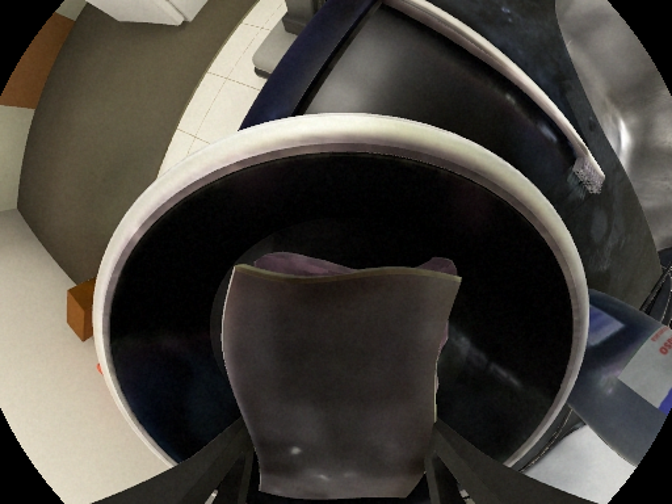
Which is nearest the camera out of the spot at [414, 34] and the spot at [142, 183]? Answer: spot at [414, 34]
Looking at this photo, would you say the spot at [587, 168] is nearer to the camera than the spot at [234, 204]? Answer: No.
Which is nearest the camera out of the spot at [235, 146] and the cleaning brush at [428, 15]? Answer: spot at [235, 146]
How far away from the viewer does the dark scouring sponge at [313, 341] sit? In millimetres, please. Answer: 73
